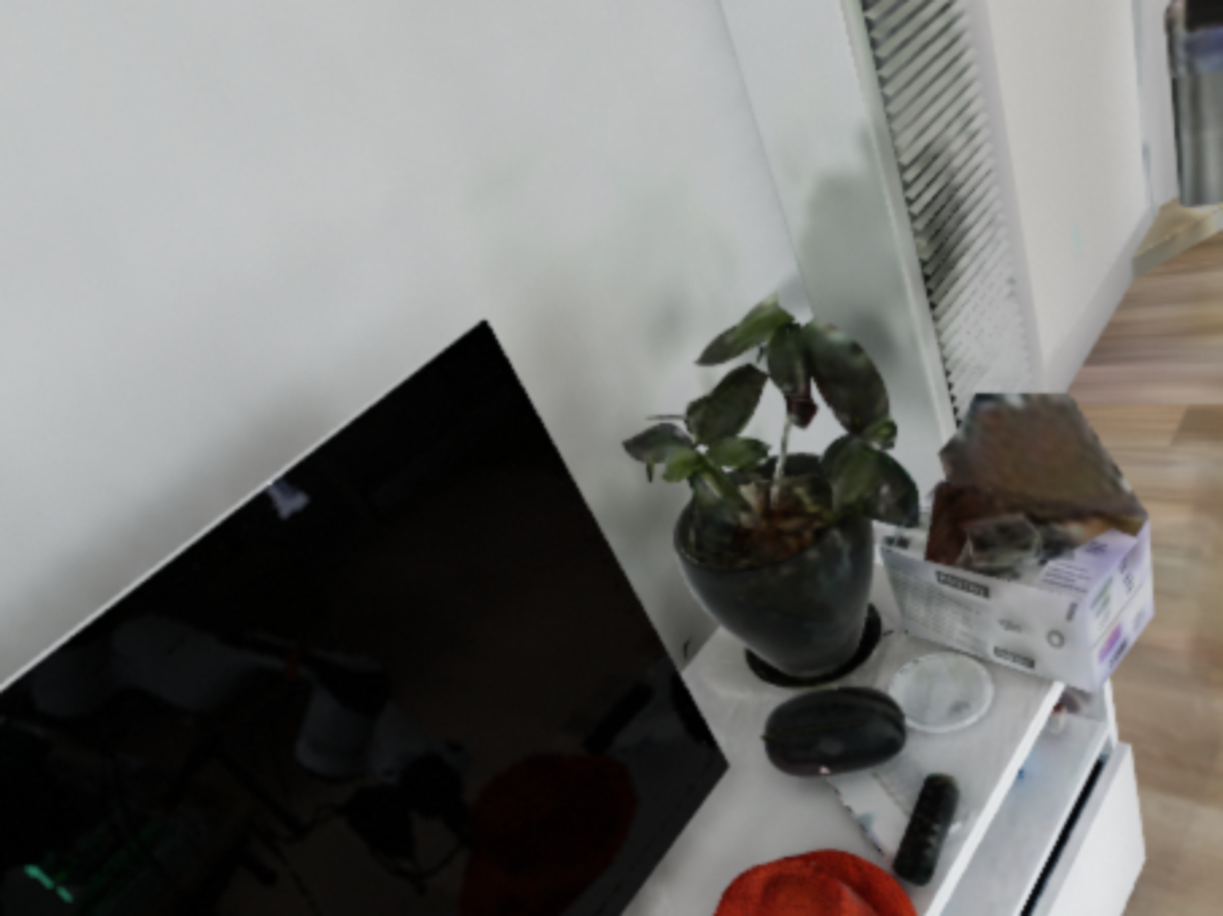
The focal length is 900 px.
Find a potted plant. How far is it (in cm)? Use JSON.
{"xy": [806, 604], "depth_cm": 98.8}
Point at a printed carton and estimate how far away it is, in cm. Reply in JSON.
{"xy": [1035, 602], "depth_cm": 92.9}
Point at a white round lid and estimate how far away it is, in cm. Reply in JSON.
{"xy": [954, 688], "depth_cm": 102.6}
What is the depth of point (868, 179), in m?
1.308
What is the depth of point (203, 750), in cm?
62.7
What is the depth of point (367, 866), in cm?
72.7
